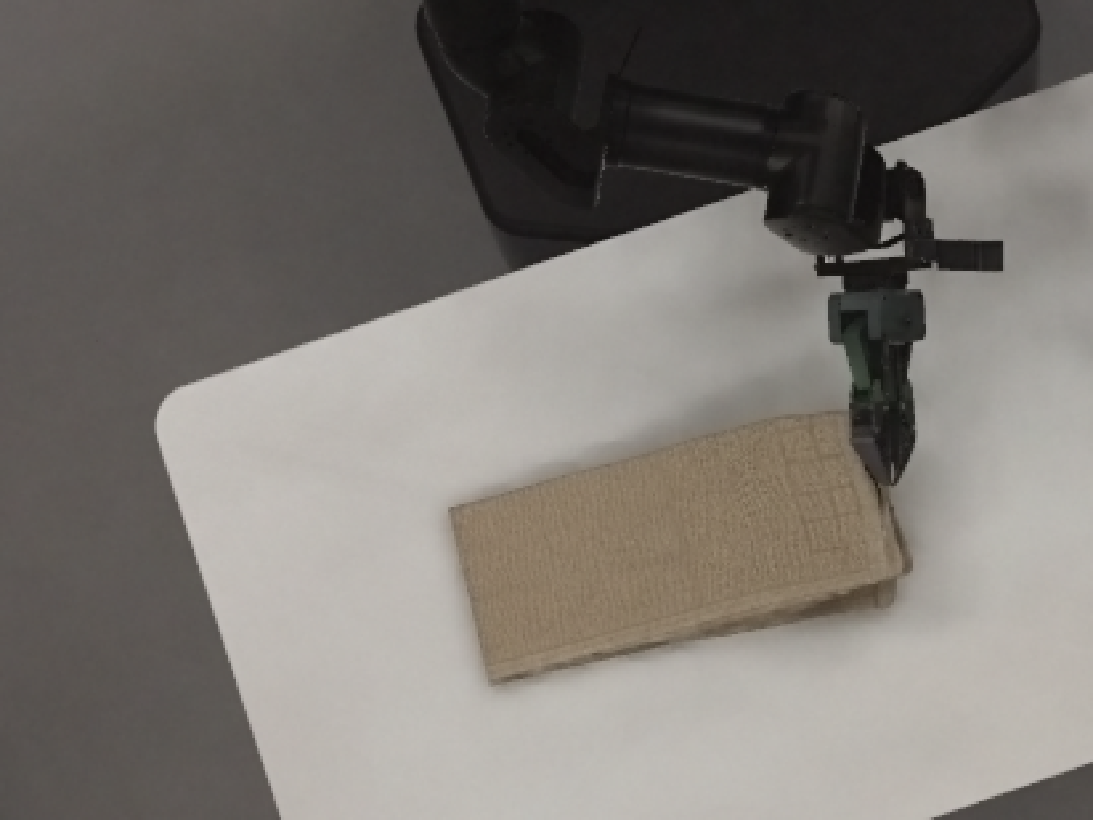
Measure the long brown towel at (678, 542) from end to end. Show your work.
Real size ≈ 39.7 cm
Endpoints: (467, 585), (890, 500)
Apparent size = sqrt((890 - 467)^2 + (585 - 500)^2) = 431 px
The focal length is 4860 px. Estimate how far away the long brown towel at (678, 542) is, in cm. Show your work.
Distance from the camera = focal length * real size / apparent size = 4860 * 39.7 / 431 = 447.7 cm
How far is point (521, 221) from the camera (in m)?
4.98
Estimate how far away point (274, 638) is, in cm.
441.8
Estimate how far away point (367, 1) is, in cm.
535.9
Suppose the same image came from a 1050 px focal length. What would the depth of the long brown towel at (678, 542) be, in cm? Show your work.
Distance from the camera = focal length * real size / apparent size = 1050 * 39.7 / 431 = 96.7 cm
